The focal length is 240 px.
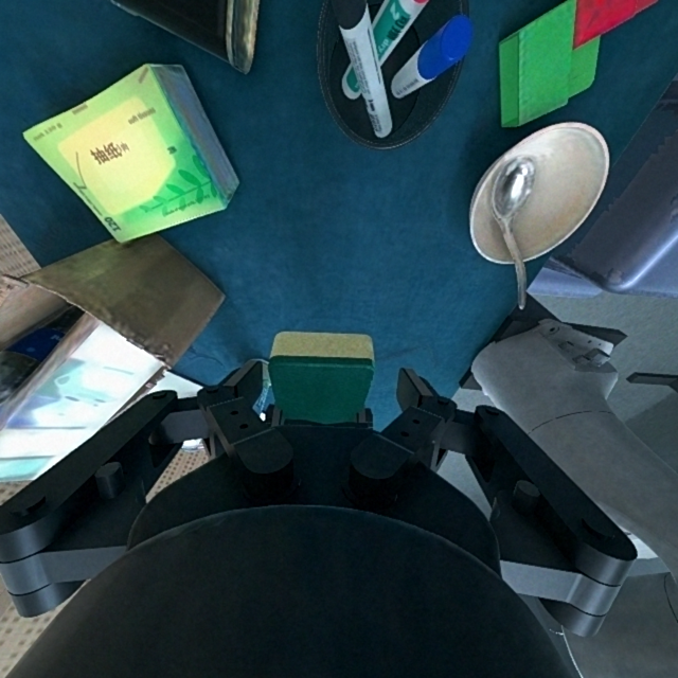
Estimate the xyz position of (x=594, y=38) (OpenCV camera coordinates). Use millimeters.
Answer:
(195, -229, 183)

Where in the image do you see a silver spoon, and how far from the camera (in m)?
[513,174], 0.259 m

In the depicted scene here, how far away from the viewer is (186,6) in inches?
6.24

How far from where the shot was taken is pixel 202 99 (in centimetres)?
22.6

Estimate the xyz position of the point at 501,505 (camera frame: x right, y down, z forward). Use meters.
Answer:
(0.045, 0.046, 0.066)

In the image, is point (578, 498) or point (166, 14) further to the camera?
point (166, 14)

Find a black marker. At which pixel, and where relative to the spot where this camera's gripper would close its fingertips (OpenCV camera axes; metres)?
(364,57), offset (0.022, -0.203, -0.002)

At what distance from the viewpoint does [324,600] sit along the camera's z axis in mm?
20

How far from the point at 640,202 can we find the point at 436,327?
280 mm

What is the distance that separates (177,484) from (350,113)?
0.310m

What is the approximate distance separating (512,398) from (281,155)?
0.443 m

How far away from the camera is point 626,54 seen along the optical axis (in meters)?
0.207

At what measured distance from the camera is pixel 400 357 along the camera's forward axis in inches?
17.62

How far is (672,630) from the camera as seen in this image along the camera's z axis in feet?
0.628

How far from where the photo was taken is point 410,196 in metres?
0.277

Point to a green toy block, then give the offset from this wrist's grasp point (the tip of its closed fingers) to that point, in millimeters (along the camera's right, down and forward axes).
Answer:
(523, 63), offset (151, -241, 33)

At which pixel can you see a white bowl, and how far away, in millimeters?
(576, 152), 221 millimeters

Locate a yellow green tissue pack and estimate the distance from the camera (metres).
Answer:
(144, 170), 0.215 metres

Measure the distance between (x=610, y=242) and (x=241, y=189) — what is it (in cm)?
48.9

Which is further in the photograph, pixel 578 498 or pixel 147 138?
pixel 147 138

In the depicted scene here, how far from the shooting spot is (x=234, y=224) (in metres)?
0.298
